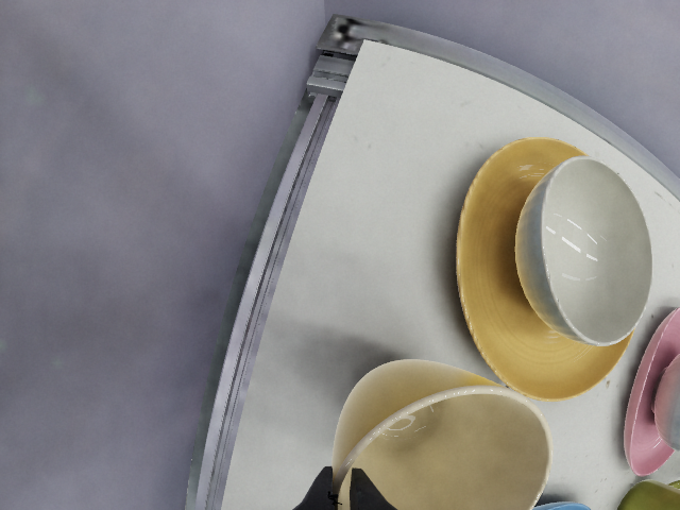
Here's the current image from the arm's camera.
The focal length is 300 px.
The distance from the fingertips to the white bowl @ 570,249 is 22 centimeters.
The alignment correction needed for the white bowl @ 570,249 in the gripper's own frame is 18 centimeters right and 4 centimeters up.
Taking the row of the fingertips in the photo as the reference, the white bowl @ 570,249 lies above it.
